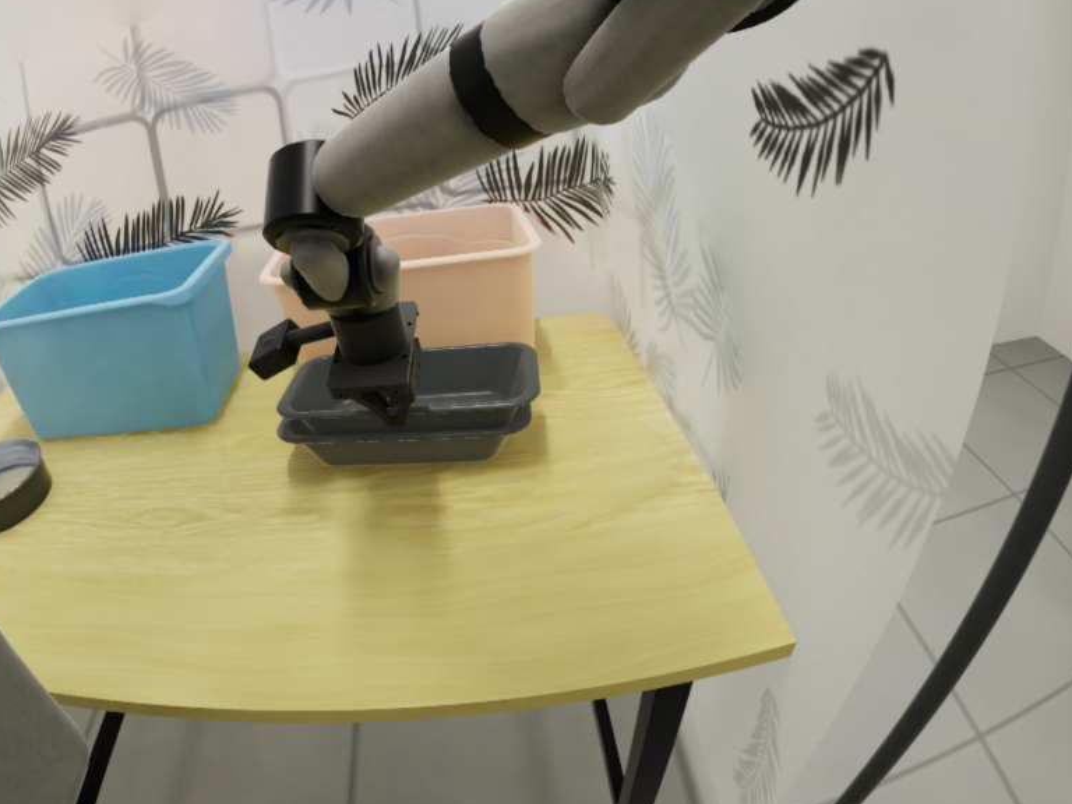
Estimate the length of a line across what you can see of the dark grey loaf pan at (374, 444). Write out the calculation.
Real size ≈ 21.6 cm
Opposite edges: (301, 444), (519, 431)
Size in the image = sqrt((519 - 301)^2 + (444 - 431)^2) = 218 px
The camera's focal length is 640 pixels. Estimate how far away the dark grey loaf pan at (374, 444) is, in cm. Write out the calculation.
Distance from the camera = focal length * real size / size in the image = 640 * 21.6 / 218 = 63.4 cm
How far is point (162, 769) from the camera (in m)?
0.985
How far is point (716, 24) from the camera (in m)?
0.176
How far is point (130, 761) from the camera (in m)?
0.996
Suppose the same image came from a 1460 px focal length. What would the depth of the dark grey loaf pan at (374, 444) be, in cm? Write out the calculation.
Distance from the camera = focal length * real size / size in the image = 1460 * 21.6 / 218 = 144.7 cm
